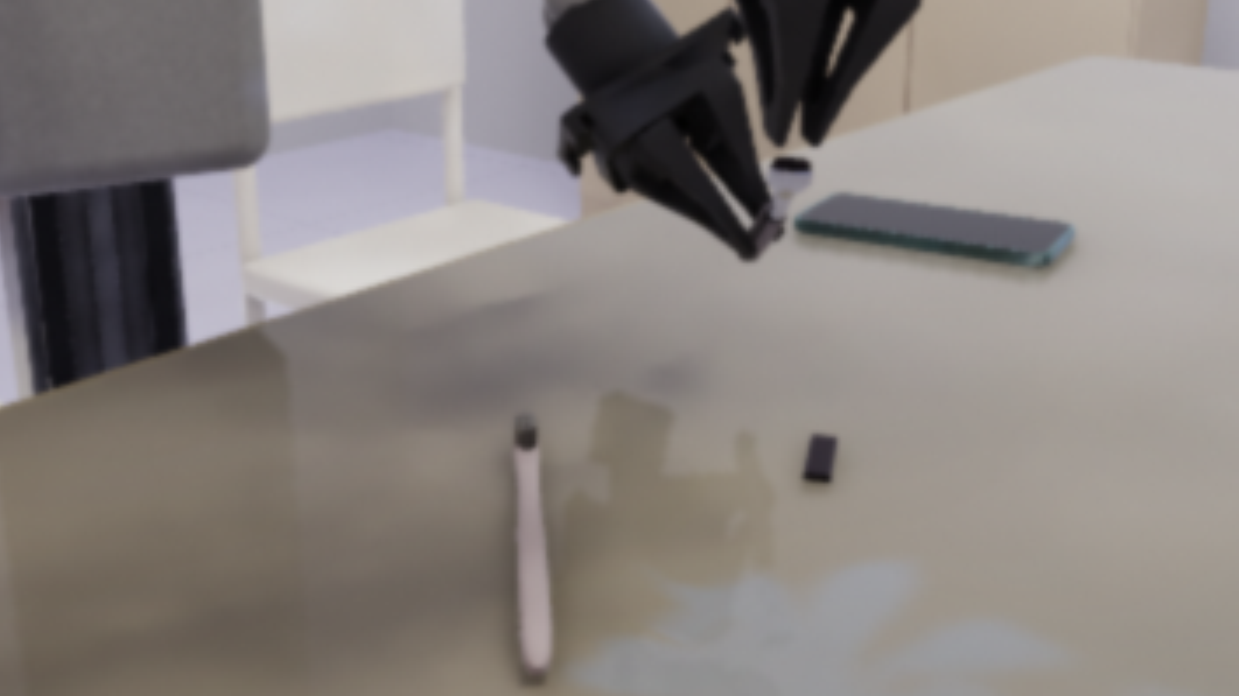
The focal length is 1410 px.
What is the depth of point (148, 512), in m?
0.551
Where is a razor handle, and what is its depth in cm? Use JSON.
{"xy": [789, 180], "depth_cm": 61.5}
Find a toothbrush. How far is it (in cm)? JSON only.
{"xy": [533, 543], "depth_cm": 50.9}
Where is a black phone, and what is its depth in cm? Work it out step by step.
Pixel: (1051, 236)
Opposite edges: (801, 211), (1066, 247)
Size in pixels = √((1066 - 801)² + (247 - 211)²) = 267 px
Real size ≈ 17.3 cm
Distance from the camera = focal length × real size / size in pixels = 1410 × 17.3 / 267 = 91.4 cm
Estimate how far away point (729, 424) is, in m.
0.634
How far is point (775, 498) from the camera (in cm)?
56.7
